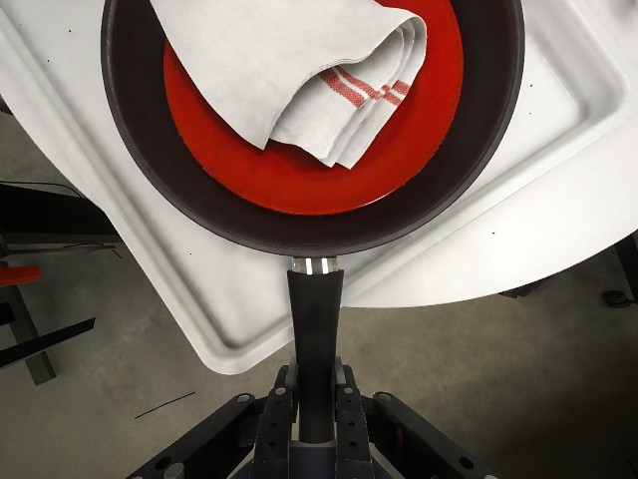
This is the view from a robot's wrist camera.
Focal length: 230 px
1. Depth comparison between pixel (349, 465) and pixel (363, 65): which is farther?
A. pixel (349, 465) B. pixel (363, 65)
B. pixel (363, 65)
2. Depth comparison between pixel (90, 208) and pixel (423, 48): which is farther?
A. pixel (90, 208) B. pixel (423, 48)
A. pixel (90, 208)
3. Depth comparison between pixel (253, 312) and pixel (393, 430): which is farther?
A. pixel (393, 430) B. pixel (253, 312)
B. pixel (253, 312)
4. Give me the range from the camera to pixel (74, 195).
A. 19.9 inches B. 37.5 inches
B. 37.5 inches
5. Length of the straight line joining pixel (423, 48) and pixel (90, 208)?
A. 11.8 inches B. 24.2 inches
B. 24.2 inches
